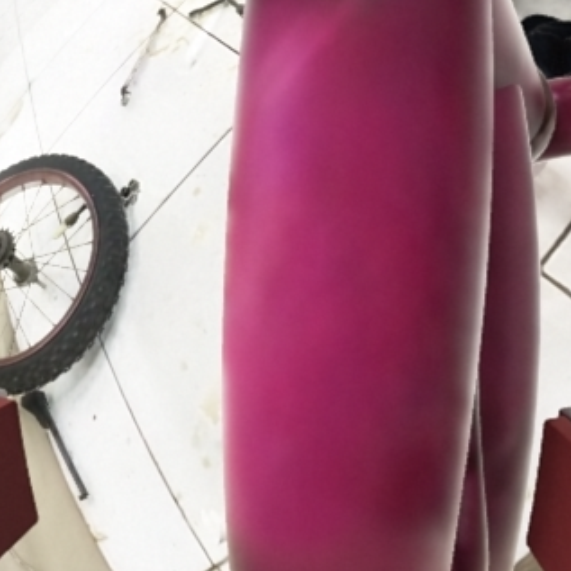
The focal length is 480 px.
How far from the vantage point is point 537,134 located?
126 mm

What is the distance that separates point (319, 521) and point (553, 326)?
35.2 cm

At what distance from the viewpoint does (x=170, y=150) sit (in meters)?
0.65

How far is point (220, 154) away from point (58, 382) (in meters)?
0.39

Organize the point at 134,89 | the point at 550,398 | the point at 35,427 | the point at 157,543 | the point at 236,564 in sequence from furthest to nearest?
the point at 134,89
the point at 35,427
the point at 157,543
the point at 550,398
the point at 236,564

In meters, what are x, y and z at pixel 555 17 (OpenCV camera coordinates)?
(0.293, -0.275, 0.401)

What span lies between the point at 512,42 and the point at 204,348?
46.4 cm

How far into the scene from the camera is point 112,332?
0.59 meters

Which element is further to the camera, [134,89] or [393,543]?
[134,89]

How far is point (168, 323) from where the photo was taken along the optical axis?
549mm

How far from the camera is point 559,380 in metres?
0.33

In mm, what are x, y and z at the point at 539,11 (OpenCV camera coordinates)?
(280, -288, 413)

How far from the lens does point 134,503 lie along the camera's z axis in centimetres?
49.6

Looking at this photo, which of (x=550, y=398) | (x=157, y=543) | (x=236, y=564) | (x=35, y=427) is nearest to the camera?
(x=236, y=564)

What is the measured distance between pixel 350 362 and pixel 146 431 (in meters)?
0.52

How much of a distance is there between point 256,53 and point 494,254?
0.215ft

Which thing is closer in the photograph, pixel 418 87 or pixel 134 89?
pixel 418 87

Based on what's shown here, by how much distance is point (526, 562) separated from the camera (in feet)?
0.97

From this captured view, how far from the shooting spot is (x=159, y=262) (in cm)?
58.9

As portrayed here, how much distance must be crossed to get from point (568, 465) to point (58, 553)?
670 millimetres

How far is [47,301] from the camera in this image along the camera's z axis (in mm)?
696

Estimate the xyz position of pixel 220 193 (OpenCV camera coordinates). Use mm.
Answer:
(-79, -109, 571)
